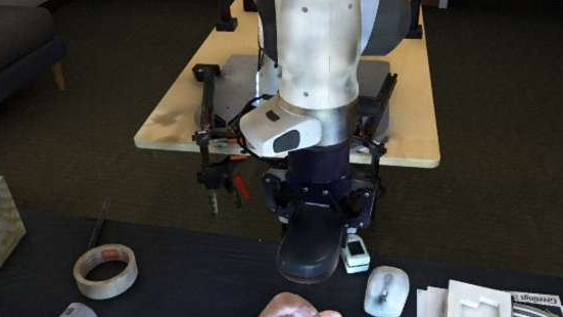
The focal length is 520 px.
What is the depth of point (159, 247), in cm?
91.9
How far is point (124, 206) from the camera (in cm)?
216.6
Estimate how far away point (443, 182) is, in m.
2.250
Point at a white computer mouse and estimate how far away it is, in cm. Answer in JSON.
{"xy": [393, 285], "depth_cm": 79.7}
